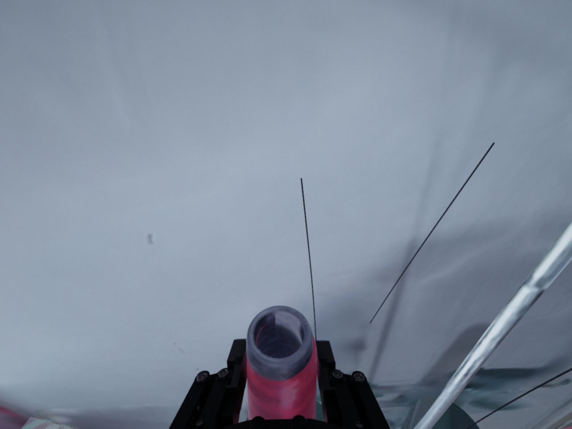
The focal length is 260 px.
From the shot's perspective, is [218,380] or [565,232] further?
[218,380]

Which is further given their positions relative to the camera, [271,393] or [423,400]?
[423,400]

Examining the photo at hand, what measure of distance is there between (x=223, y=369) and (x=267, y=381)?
2.4cm

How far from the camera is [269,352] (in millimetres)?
158

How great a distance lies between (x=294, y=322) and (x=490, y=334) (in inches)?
3.28

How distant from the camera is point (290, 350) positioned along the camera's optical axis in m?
0.157

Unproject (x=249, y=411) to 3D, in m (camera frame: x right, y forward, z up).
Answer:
(-0.023, 0.159, -0.120)

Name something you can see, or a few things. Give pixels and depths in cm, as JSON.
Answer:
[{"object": "green thread stand", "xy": [419, 411], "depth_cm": 25.5}]

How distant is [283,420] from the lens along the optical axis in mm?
101

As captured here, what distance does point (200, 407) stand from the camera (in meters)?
0.124

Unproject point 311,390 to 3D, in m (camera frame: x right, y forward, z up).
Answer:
(0.013, 0.135, -0.091)

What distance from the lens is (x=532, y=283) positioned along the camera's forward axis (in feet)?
0.277

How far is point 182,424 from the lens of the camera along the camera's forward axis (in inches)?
4.05

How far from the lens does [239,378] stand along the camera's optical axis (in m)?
0.125

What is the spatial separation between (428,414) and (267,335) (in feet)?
0.342

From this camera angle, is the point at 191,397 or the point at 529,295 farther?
the point at 191,397

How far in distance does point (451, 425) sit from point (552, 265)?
0.260m

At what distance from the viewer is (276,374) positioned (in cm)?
11.5
